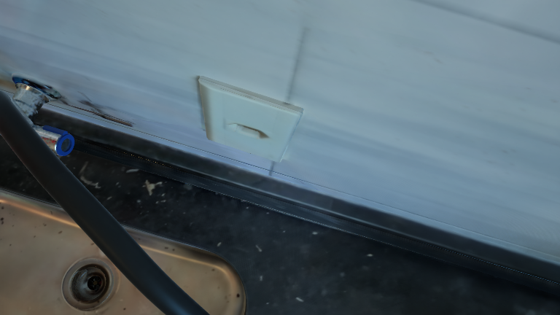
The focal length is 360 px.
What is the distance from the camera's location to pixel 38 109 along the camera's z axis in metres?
0.39

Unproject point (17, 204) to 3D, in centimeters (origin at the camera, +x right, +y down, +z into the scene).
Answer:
(-49.8, 8.9, 68.8)

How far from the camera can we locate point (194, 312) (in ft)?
0.89

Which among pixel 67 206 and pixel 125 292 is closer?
pixel 67 206

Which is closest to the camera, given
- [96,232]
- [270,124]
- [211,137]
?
[96,232]

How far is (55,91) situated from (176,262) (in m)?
0.40

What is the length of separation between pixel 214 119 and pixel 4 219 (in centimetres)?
60.1

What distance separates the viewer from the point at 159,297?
25.6 centimetres

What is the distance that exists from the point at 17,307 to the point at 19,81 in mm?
477

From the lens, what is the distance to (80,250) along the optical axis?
68.9 centimetres

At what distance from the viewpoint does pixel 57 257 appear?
0.68 metres

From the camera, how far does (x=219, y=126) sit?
1.106ft

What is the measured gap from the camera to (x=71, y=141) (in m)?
0.38

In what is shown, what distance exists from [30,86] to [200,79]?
236 millimetres

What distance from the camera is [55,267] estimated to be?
26.57 inches

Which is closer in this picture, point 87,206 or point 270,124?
point 87,206

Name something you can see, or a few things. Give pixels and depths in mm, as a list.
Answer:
- black tap spout [74,193]: 251 mm
- cream wall socket [266,125]: 304 mm

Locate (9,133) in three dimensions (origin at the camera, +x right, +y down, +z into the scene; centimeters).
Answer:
(-20.1, -1.8, 26.9)
